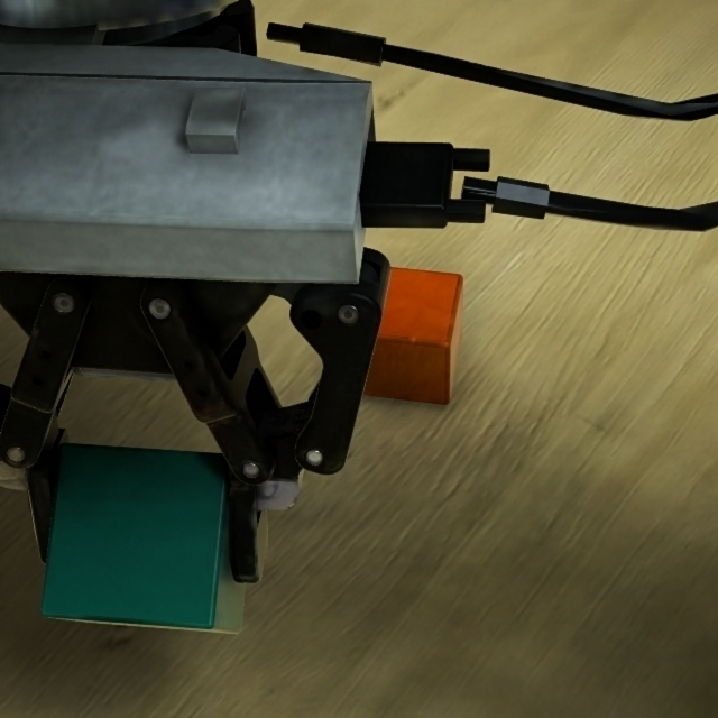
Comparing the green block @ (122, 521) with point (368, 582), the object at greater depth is point (368, 582).
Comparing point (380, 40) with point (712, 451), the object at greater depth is point (712, 451).
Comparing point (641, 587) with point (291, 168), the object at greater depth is point (641, 587).
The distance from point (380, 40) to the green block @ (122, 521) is 15.9 cm.
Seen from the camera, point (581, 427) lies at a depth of 63.1 cm.
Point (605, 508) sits 60.6 cm from the camera.
